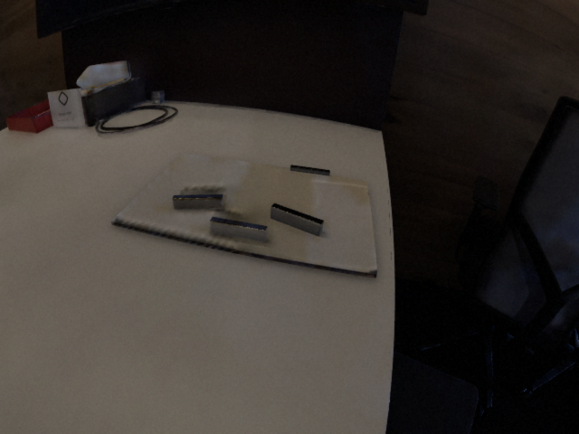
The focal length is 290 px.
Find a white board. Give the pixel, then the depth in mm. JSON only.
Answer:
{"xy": [151, 210], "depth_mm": 312}

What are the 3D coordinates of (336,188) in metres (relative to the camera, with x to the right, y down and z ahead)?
(0.064, -0.039, 0.389)

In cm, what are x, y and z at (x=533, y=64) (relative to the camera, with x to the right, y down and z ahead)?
(83.8, -52.4, 62.9)

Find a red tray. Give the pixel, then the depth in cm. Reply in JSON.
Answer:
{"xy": [27, 122], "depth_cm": 53.3}

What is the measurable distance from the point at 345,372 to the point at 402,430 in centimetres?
9.1

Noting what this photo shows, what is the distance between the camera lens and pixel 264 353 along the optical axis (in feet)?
0.641

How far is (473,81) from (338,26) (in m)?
0.541

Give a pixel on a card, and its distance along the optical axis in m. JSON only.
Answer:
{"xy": [61, 104], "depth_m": 0.540}

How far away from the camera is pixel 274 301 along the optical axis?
236 millimetres

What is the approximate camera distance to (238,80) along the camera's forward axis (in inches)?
27.16

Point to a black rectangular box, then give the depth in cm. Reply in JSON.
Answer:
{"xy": [98, 110], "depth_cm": 57.3}

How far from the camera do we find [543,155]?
0.419m

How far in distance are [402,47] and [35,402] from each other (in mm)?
1094

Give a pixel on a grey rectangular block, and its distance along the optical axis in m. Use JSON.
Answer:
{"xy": [308, 221], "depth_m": 0.297}

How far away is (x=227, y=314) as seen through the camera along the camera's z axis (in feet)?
0.723

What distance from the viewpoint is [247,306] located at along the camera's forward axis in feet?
0.752

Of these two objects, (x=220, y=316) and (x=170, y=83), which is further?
(x=170, y=83)

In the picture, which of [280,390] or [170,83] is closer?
[280,390]

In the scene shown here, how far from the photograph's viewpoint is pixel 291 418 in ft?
0.511

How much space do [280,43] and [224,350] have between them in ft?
2.192

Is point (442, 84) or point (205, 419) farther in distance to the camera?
point (442, 84)

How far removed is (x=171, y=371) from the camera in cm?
17.2
